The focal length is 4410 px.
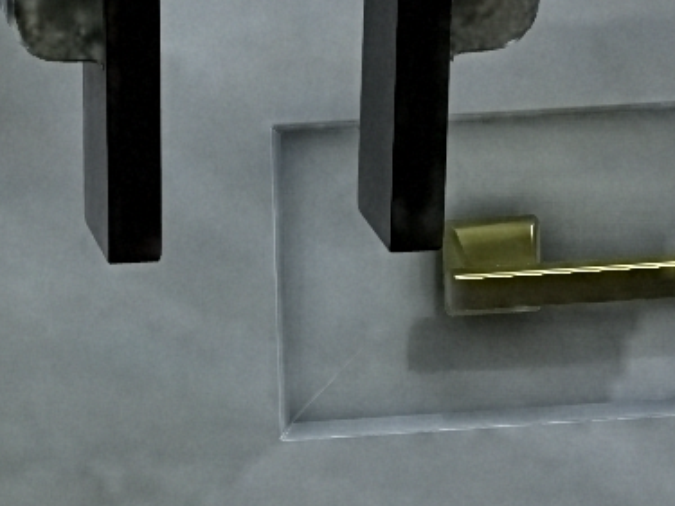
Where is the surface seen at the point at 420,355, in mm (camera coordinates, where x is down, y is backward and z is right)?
(23, -969, 18)

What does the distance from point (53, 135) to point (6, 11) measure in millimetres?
388

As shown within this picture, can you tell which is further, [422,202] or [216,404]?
[216,404]

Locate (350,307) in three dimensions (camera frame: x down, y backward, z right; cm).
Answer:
(1.2, -96.4, 0.3)

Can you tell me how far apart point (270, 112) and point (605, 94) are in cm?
7.3

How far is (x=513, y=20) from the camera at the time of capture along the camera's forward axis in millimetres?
565

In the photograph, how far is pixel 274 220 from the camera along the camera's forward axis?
3.127ft

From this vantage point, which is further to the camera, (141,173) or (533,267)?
(533,267)

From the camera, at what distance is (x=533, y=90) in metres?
0.953

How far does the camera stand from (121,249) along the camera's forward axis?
0.560 meters

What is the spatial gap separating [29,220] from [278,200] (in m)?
0.054

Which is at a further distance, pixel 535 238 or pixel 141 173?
pixel 535 238

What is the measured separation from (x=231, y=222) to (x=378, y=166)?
1.246 ft

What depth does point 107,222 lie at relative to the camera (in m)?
0.561

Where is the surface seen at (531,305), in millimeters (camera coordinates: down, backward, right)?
(11, -942, 41)

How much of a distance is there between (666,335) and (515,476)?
0.149 feet

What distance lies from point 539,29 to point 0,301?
5.11 inches

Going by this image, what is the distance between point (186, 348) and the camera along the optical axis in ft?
3.142

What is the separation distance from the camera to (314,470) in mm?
969

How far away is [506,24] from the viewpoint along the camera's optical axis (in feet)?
1.852

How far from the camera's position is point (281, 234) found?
95.7 centimetres
